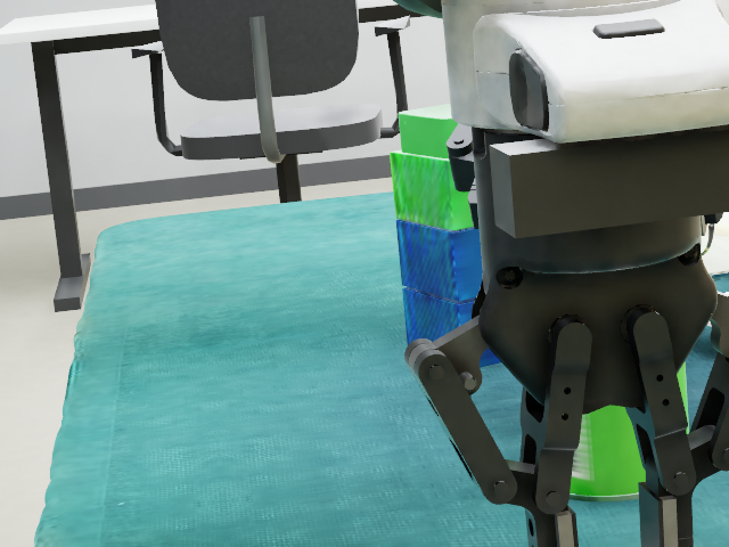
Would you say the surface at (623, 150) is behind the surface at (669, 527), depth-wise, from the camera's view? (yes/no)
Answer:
no
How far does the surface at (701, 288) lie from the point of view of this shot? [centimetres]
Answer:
64.3 centimetres, roughly.
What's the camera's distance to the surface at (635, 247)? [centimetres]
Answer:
The camera is 60.8 centimetres from the surface at (635, 247).
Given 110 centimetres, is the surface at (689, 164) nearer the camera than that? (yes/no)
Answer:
yes
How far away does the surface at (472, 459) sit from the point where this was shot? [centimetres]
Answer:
63.9 centimetres, roughly.
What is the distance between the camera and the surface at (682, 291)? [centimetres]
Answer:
Its depth is about 64.2 centimetres.
